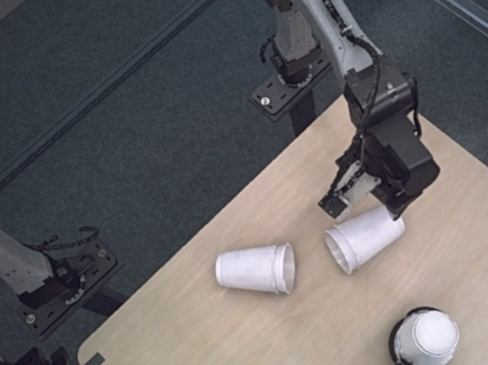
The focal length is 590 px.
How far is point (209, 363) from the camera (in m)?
1.064
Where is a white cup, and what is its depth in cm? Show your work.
Pixel: (236, 268)
Opposite edges: (248, 248), (248, 288)
Apparent size = 288 - 248 = 40 px
True size ≈ 7.1 cm
Depth = focal length * true size / apparent size = 590 * 7.1 / 40 = 104.7 cm
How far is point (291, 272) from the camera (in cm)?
110.1
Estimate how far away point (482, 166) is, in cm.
113.9
